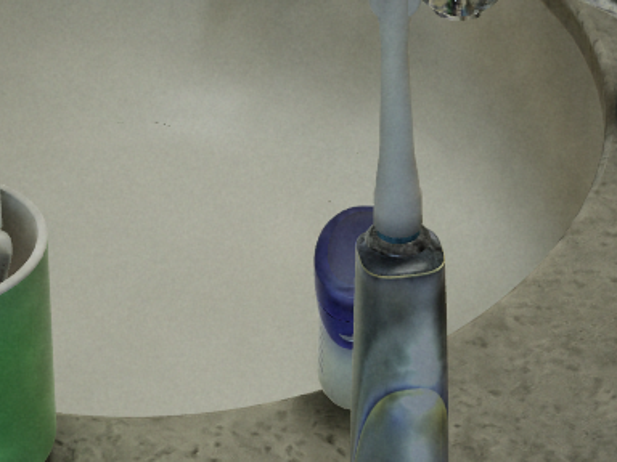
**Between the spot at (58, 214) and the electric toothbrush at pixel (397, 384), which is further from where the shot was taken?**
The spot at (58, 214)

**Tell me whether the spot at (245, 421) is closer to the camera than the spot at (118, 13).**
Yes

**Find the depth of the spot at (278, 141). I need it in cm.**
117.0 centimeters

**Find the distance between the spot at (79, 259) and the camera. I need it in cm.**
110.1 centimeters

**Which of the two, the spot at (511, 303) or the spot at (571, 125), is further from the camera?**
The spot at (571, 125)

